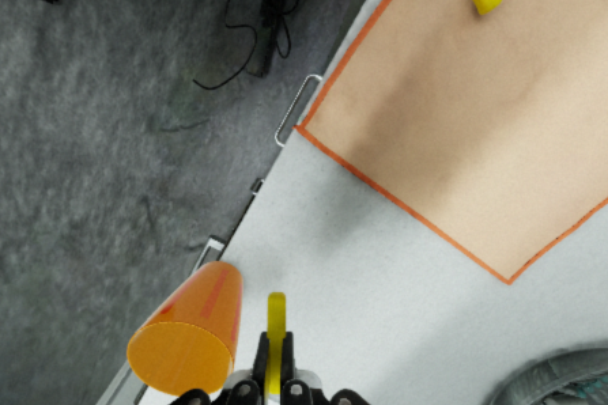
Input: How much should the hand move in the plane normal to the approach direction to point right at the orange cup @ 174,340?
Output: Move the gripper 9.7 cm to the left and 3.4 cm down.
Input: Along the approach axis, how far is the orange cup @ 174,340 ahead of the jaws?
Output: Close to 6.4 cm.
